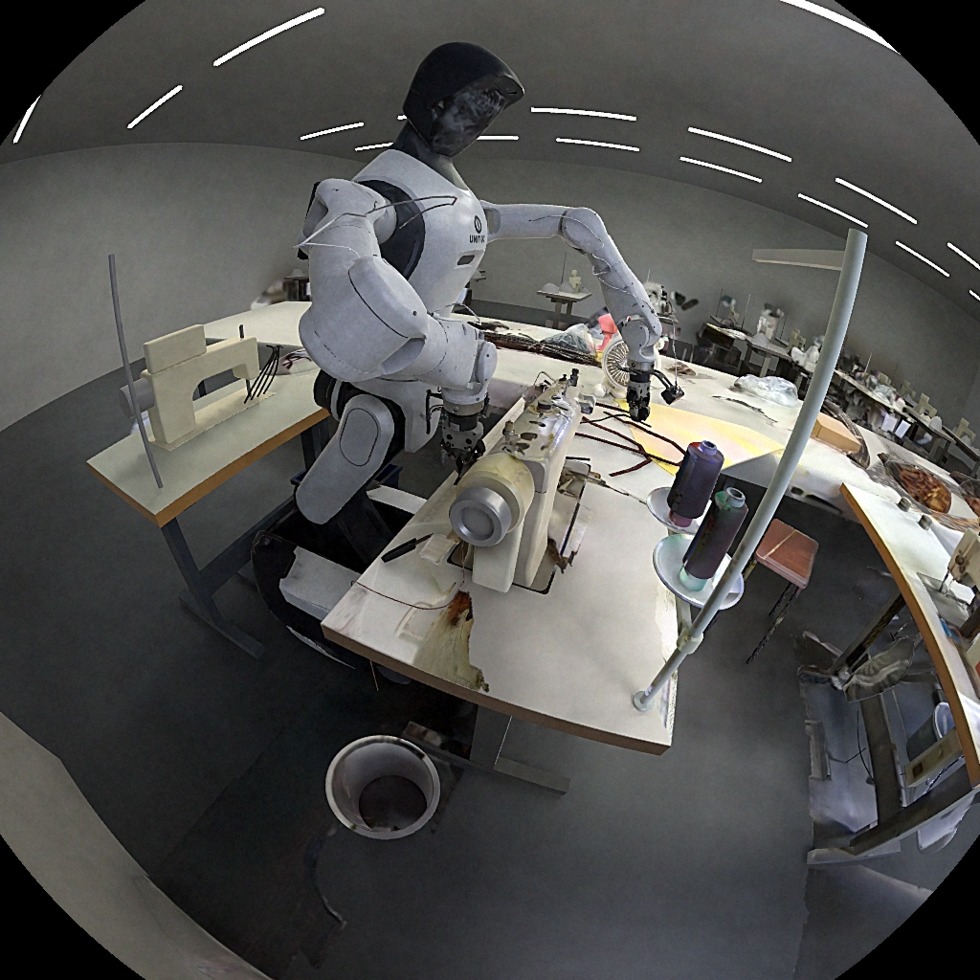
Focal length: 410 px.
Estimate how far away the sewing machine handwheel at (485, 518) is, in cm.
50.9
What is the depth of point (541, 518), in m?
0.620
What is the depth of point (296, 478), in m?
1.823
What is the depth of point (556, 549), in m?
0.761
